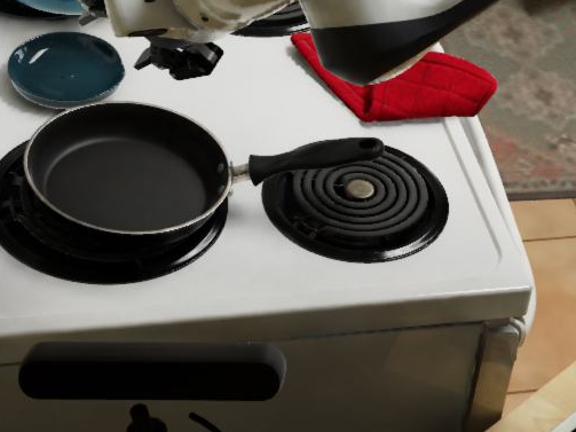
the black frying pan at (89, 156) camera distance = 189 centimeters.
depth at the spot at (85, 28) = 209 centimeters.
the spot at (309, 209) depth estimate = 187 centimeters.
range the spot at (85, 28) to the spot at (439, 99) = 41 centimeters.
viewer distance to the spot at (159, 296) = 177 centimeters.
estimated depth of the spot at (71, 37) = 204 centimeters.
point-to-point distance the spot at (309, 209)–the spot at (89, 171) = 23 centimeters.
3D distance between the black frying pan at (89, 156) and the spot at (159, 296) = 20 centimeters.
